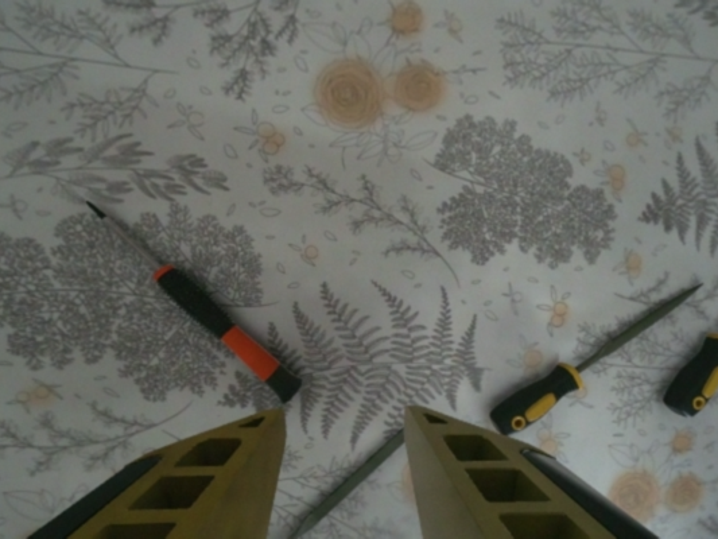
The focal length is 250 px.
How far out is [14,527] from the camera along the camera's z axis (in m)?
0.125

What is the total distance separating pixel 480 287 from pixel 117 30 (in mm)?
243

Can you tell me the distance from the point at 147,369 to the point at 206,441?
0.105m

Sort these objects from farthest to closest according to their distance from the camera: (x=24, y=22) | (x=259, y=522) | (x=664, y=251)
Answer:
(x=664, y=251), (x=24, y=22), (x=259, y=522)

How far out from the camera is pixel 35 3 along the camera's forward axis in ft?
0.388

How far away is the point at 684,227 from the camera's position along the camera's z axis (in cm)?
17.8

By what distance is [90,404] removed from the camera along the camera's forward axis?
0.128 metres

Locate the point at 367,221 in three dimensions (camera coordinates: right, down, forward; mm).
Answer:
(4, -28, 146)

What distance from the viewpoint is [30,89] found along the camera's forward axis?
0.391 ft

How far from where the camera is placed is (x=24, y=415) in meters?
0.124

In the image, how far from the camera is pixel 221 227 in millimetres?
135

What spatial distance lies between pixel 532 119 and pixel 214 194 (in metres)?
0.196

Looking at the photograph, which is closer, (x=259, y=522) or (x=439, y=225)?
(x=259, y=522)

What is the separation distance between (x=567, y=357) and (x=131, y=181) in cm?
28.0

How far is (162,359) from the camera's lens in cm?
13.3

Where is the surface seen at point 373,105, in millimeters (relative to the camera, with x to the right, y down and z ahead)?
(7, -95, 144)

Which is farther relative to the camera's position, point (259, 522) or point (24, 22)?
point (24, 22)

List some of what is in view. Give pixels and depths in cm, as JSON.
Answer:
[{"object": "long yellow black file", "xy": [703, 376], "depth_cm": 16.8}]
